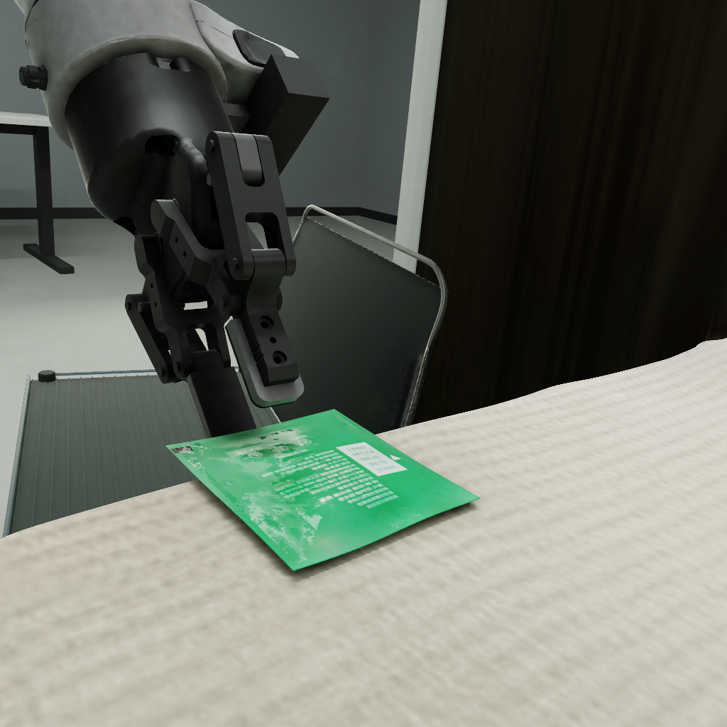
<question>Can you tell how far the green packet at (314, 500) is from the camera? Answer in a sentence.</question>
<answer>In camera coordinates, the green packet at (314, 500) has a depth of 252 millimetres.</answer>
<question>Roughly how far is point (114, 510) from the green packet at (314, 500) in the actual scene? Answer in a sentence.</question>
<answer>From point (114, 510) to the green packet at (314, 500) it is 69 millimetres.</answer>
<question>So how far away from us is point (532, 135) in this picture? Tell me briefly.</question>
<answer>The scene depth at point (532, 135) is 845 millimetres.</answer>
